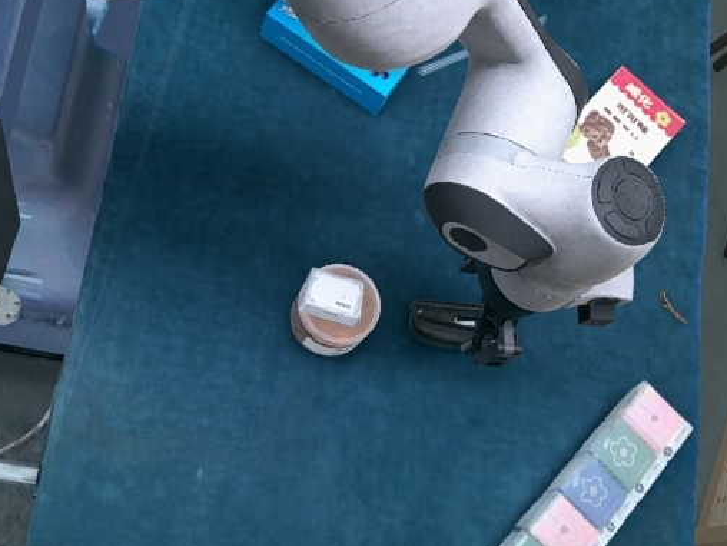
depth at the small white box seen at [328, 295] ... 107.6cm
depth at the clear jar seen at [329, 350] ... 112.9cm
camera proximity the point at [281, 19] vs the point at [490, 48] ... The point at [490, 48]
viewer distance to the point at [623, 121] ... 127.3cm
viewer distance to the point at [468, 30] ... 82.5cm
